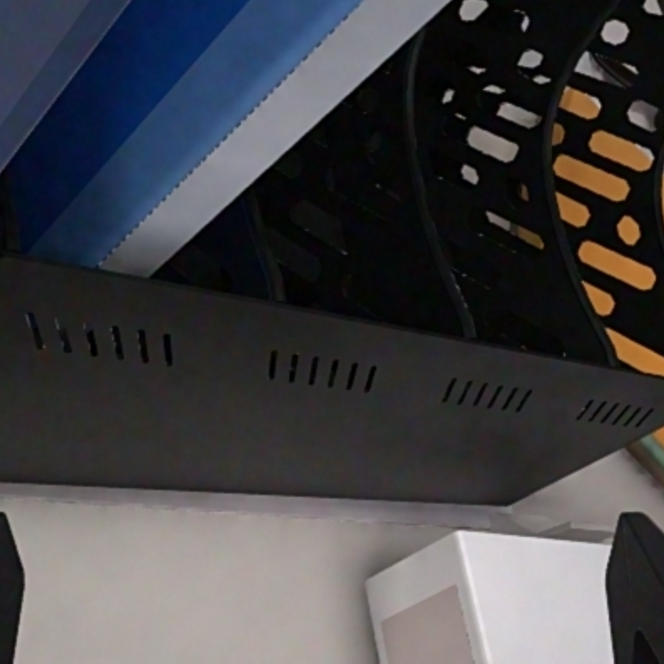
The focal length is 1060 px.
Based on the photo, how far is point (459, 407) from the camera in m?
0.39

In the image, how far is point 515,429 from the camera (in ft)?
1.40

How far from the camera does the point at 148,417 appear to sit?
0.34 m

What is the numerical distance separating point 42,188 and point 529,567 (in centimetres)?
24.1

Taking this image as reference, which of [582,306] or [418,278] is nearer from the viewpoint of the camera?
[418,278]

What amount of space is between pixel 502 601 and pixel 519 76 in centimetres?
21.8

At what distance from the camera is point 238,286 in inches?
12.36

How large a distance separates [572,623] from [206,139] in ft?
0.88

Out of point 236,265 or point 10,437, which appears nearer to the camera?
point 236,265

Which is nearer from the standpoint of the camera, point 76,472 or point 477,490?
point 76,472

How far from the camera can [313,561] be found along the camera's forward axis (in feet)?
1.45

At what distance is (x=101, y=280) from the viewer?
266 millimetres

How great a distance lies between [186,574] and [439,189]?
0.671 feet

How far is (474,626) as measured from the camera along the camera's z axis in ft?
1.30

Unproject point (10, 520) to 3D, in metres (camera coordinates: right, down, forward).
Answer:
(-0.112, 0.066, 0.368)

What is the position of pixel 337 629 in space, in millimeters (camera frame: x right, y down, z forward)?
(2, 124, 434)

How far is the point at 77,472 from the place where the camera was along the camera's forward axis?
1.226ft
